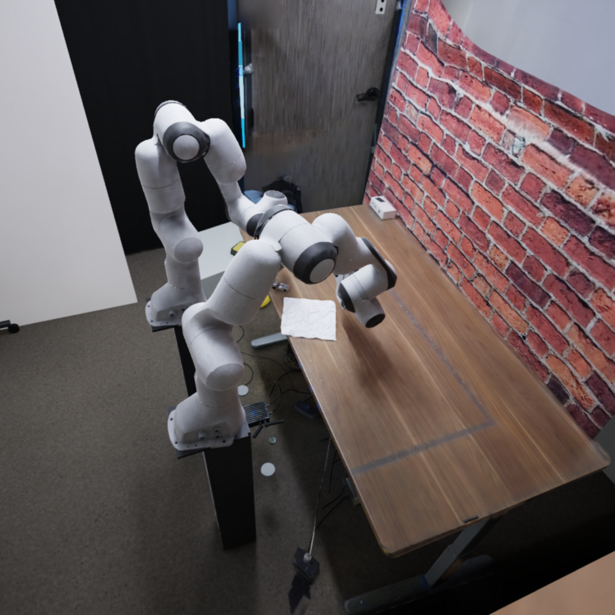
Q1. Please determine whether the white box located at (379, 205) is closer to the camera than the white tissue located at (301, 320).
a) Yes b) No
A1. b)

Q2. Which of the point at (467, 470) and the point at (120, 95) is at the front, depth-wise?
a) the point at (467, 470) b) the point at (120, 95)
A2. a)

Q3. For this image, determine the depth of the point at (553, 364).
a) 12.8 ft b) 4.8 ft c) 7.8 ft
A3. b)

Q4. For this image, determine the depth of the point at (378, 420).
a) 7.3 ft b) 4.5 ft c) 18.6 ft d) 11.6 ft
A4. b)

